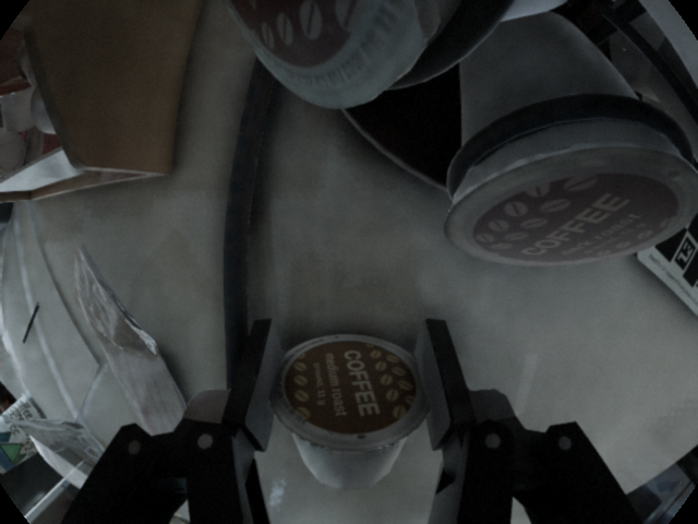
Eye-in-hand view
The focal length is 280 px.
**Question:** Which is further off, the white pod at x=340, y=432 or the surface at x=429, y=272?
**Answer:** The surface at x=429, y=272.

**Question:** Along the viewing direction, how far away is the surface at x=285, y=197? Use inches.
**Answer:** ~4.0 in.

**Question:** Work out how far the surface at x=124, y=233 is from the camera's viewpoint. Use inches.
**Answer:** ~4.5 in.

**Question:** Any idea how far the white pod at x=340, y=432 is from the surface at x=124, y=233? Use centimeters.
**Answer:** ~13.6 cm.

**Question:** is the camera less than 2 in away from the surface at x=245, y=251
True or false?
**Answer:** False.

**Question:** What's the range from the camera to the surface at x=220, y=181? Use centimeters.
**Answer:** ~10.3 cm.

